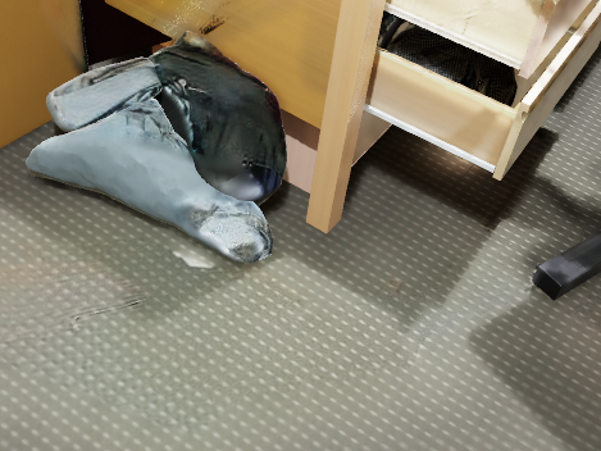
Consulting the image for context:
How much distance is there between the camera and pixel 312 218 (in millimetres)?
1999

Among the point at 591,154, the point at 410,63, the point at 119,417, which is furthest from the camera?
the point at 591,154

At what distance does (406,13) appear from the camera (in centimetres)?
165.7

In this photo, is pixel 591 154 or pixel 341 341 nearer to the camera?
pixel 341 341

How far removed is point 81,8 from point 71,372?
2.940 feet

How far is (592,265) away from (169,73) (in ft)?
3.423

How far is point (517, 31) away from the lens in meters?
1.555

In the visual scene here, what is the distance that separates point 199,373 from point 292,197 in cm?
55.1

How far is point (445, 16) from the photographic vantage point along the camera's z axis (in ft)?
5.314

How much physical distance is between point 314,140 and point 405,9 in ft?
1.359

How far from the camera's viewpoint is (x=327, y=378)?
1734 mm

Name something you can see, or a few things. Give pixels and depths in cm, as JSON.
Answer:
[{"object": "crumpled grey clothing", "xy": [140, 142], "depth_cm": 183.8}]

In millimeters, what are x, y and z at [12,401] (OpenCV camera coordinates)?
(-560, 342, 1626)

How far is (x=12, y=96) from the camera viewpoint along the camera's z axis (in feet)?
6.643

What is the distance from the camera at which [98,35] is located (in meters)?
2.097

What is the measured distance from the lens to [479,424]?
5.563 feet

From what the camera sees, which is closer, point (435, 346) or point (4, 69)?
point (435, 346)

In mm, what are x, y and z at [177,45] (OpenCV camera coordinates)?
(-276, -403, 1912)
